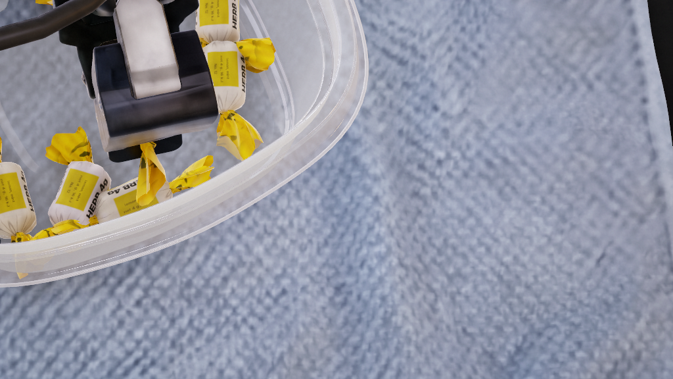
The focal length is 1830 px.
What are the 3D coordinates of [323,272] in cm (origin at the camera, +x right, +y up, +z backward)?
(-0.5, -2.8, -61.8)

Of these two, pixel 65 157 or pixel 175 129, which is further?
pixel 65 157

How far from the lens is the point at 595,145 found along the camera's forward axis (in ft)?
2.11

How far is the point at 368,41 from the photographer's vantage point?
65.5cm

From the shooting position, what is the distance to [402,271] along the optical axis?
0.61 m

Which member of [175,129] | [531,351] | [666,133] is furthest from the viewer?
[666,133]

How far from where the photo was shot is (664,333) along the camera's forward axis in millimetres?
614

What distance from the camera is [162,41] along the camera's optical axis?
424mm

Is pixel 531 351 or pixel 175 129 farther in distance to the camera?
pixel 531 351

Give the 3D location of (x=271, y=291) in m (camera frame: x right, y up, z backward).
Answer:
(-0.022, -0.034, -0.613)

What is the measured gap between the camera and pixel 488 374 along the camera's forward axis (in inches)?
23.77

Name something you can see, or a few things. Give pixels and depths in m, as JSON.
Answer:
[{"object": "yellow candy", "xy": [156, 176], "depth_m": 0.523}]

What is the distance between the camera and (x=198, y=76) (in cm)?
42.3

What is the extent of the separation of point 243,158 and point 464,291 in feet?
0.29

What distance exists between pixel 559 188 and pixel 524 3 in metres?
0.07

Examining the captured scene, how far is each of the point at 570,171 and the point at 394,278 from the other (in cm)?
7.7

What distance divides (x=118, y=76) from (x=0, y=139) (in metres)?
0.21

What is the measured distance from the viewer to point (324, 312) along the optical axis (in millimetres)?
609
